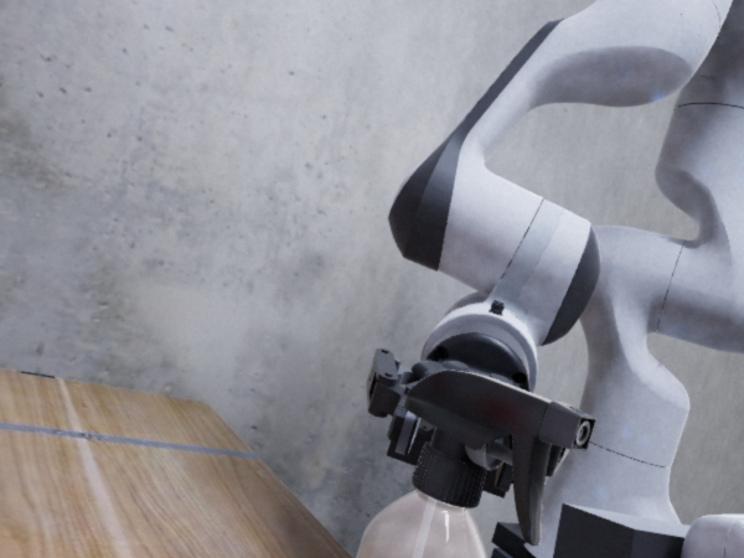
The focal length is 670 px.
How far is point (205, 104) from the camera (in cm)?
97.7
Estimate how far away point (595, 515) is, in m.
0.173
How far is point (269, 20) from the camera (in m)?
1.006
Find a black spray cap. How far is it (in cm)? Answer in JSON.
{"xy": [482, 409], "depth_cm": 29.3}
